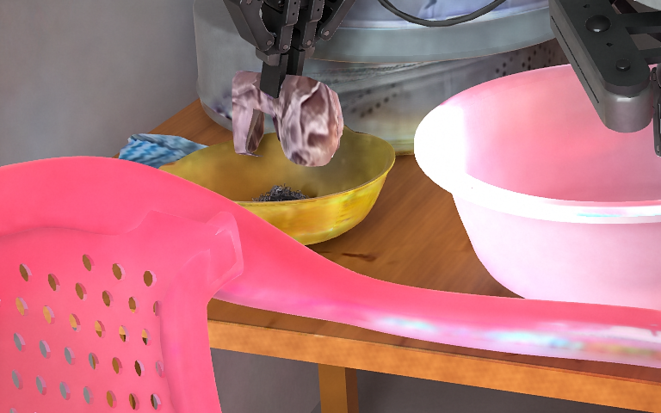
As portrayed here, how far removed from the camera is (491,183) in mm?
1190

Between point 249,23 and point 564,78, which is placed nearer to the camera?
point 249,23

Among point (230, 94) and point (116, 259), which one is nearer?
point (116, 259)

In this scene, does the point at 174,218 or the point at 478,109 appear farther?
the point at 478,109

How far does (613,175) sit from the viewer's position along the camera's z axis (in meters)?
1.240

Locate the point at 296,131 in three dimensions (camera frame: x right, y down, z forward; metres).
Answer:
(-0.026, -0.058, 1.133)

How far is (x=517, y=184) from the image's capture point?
1.213 m

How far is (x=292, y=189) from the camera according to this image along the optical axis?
126.1 cm

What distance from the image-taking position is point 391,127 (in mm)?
1340

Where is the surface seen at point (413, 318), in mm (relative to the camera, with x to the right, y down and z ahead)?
(51, 69, 905)

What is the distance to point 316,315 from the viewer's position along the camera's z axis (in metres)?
0.908

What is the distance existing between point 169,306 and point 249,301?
0.084 meters

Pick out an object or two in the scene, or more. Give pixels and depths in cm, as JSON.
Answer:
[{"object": "pink plastic armchair", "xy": [241, 262], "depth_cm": 85.5}, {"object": "brown rag", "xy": [313, 122], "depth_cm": 111.9}]

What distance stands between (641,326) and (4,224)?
0.387 meters

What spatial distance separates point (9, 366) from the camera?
0.697m

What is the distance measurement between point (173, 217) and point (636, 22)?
0.940 feet

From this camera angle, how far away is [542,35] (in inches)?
50.37

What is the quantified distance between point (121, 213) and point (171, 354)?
0.272ft
